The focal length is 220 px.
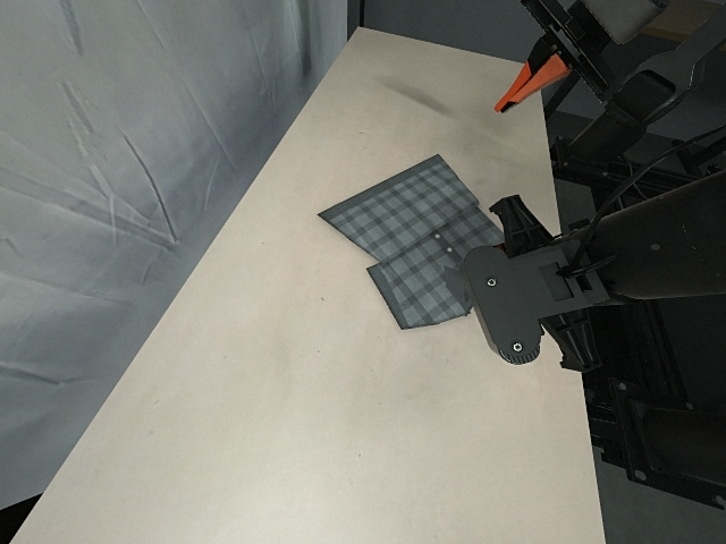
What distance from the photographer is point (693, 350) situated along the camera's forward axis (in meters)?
0.388

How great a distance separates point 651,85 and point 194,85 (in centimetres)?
86.5

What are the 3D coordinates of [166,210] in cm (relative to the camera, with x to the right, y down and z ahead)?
(-38.7, -12.1, 42.7)

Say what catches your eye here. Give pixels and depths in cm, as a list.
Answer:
- plaid shirt (414,253): 41.1 cm

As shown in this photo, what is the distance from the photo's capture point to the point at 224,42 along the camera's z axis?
17.55 inches

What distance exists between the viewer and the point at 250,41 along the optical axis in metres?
0.506

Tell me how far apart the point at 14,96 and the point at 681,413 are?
2.822ft

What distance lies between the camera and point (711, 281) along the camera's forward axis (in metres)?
0.100

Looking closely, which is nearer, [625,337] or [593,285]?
[593,285]

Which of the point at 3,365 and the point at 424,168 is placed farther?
the point at 424,168

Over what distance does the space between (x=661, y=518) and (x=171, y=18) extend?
2099mm

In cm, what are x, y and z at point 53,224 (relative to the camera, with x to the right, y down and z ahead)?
(-40.9, -6.2, 28.8)

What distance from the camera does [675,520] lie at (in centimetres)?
86.0

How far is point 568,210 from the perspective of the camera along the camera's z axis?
60.63 inches

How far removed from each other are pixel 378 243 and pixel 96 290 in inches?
18.55

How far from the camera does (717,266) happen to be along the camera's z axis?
0.095 metres

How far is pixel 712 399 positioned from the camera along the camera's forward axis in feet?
1.165

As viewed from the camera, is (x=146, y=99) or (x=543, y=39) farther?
(x=146, y=99)
